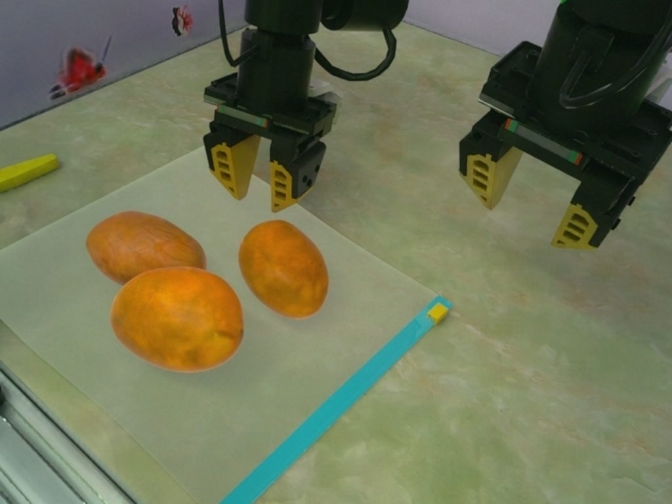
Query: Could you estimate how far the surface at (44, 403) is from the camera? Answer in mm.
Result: 440mm
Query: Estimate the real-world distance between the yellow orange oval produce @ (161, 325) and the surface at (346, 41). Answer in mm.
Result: 589mm
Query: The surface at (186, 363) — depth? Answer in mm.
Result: 421mm
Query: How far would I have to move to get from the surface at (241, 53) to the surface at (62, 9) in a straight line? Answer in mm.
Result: 435mm
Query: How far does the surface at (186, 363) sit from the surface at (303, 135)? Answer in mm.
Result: 193mm
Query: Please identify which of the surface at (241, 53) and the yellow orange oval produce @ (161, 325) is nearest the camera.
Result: The yellow orange oval produce @ (161, 325)
